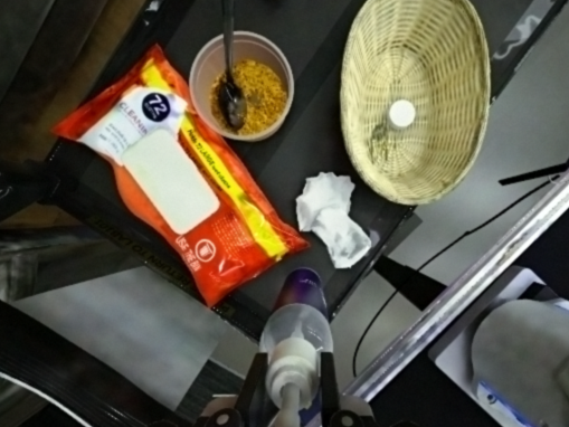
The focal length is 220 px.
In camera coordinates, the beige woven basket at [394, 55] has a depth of 28.0 cm.
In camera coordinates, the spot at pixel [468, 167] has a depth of 22.0 cm.
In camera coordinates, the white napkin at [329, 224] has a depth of 27.1 cm.
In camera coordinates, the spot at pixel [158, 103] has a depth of 27.1 cm.
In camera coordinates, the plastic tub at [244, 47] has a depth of 28.1 cm.
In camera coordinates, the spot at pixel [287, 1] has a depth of 30.1 cm.
